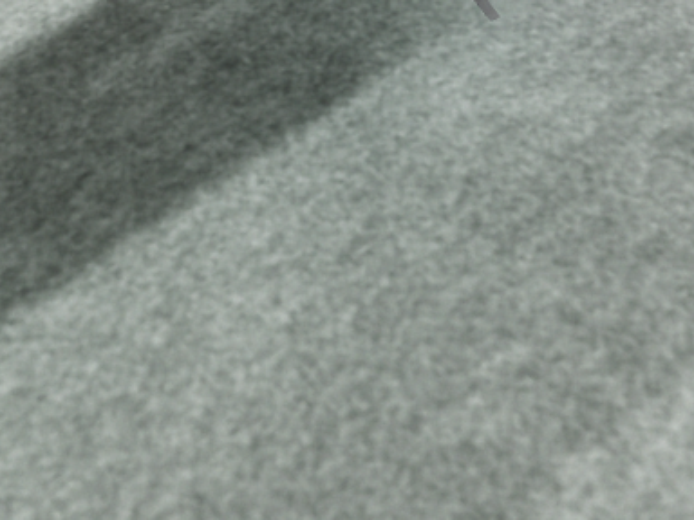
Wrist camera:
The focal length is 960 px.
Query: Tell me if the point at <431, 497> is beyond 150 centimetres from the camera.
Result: no
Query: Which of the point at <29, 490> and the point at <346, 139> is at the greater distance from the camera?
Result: the point at <346, 139>
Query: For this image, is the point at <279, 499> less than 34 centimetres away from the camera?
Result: no
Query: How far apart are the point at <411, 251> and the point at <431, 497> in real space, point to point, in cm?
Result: approximately 25 centimetres
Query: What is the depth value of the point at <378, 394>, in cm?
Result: approximately 89 centimetres
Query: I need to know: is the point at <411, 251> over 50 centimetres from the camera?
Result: yes
